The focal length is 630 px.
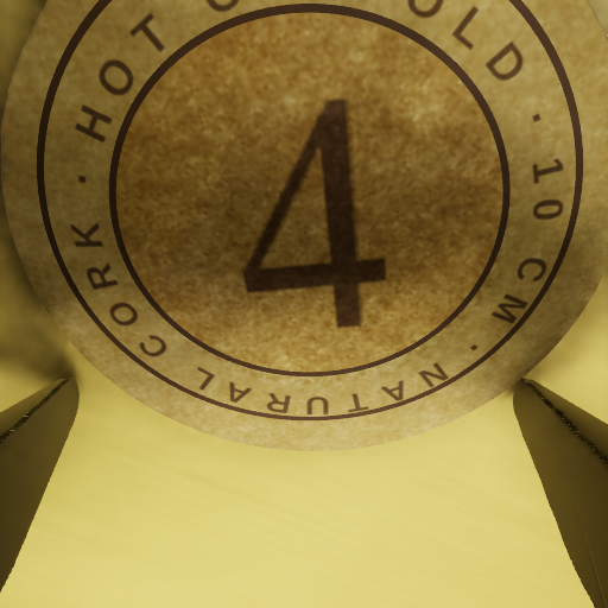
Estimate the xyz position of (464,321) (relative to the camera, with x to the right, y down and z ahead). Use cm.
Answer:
(2.9, 0.3, 11.2)

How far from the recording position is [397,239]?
0.104m

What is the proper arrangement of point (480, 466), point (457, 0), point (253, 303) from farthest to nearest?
point (480, 466) → point (253, 303) → point (457, 0)

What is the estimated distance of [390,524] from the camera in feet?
0.486

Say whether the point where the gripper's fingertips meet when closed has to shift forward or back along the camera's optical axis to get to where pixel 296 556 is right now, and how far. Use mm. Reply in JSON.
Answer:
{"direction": "forward", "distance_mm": 25}

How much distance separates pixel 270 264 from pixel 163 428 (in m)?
0.048

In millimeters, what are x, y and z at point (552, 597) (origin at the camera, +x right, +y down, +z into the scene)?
(64, 76, 163)

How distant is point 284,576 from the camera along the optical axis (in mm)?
159

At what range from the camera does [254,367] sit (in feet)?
0.386

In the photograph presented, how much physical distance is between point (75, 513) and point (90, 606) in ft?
0.119

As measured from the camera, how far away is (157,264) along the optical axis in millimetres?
106

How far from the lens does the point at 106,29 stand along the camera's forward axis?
0.285 feet

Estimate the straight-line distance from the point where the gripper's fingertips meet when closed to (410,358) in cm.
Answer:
2.5

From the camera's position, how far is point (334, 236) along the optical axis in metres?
0.103

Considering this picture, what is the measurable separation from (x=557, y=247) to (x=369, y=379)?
4.0 centimetres

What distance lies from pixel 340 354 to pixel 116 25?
0.064 metres

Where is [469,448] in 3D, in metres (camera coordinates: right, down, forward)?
(0.035, 0.031, 0.135)

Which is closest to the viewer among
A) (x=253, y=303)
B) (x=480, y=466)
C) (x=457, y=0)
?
(x=457, y=0)

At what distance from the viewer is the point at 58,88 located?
9.1 centimetres

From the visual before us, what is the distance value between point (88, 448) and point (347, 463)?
56 mm

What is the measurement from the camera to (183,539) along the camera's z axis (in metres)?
0.151

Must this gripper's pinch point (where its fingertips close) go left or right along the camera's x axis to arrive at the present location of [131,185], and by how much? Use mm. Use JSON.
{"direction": "left", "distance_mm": 25}

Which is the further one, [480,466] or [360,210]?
[480,466]

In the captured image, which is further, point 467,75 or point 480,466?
point 480,466

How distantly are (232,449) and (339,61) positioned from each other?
0.083 m

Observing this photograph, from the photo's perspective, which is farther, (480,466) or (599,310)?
(480,466)

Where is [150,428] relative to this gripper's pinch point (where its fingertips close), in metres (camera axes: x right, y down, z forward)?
(-0.031, 0.011, 0.003)
